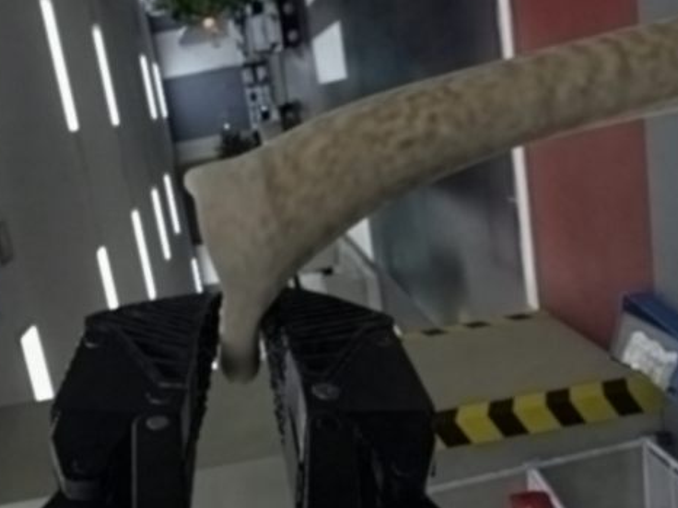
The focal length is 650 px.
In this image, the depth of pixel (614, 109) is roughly 14.4cm.
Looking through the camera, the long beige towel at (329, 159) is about 13.4cm away.
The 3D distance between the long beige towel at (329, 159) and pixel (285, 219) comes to 1.5cm.
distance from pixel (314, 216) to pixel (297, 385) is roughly 3.4cm
